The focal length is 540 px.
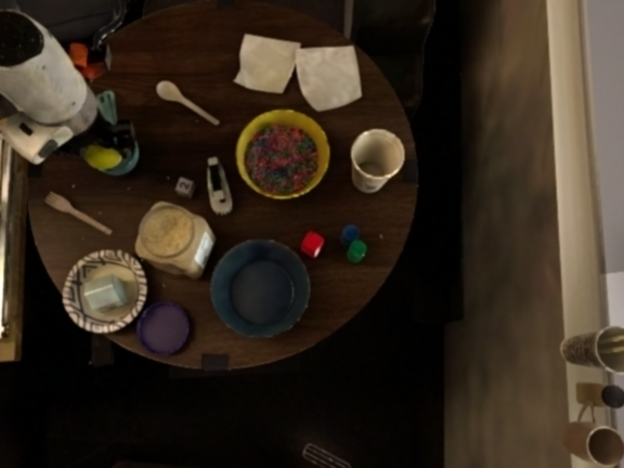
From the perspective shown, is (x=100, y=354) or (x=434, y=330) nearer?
(x=100, y=354)

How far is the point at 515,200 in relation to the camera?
1533mm

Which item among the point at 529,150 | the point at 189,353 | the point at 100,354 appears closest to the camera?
the point at 189,353

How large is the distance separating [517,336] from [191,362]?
0.916m

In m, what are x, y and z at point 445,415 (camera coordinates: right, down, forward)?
(0.511, 0.695, 2.082)

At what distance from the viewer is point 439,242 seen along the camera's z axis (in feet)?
7.026

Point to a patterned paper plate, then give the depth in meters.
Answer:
[99,259], 0.972 meters

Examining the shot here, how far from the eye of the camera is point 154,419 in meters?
1.951

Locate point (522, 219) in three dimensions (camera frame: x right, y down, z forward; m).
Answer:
(0.566, -0.039, 1.473)

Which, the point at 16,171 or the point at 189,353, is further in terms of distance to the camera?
the point at 16,171

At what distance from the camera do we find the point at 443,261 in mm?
2124

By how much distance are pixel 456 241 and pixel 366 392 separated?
25.96 inches

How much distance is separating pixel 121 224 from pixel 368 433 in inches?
52.57

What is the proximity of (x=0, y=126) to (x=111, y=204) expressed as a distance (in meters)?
0.491

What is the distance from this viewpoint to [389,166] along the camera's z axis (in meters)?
1.020

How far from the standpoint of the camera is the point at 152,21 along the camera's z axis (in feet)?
3.692

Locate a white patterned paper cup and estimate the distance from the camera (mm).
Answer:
(378, 150), 1013 mm

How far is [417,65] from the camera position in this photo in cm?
163.8

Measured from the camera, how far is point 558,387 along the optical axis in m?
1.222

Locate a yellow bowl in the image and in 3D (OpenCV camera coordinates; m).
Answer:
[307, 124], at (-0.010, -0.210, 1.025)

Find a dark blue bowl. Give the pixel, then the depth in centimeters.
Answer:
[271,285], 99.8 centimeters
